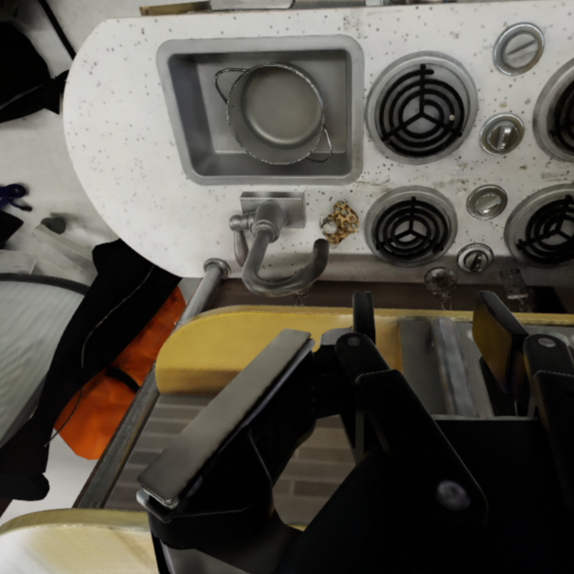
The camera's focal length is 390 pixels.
Tell me if the stove knob near (504, 137) is nearer to the camera than 200 mm. True or false?
False
the depth at the faucet near (290, 287), in millimeters?
About 415 mm
Find the depth of the tap lever near (237, 220). [millimeters]
About 545 mm
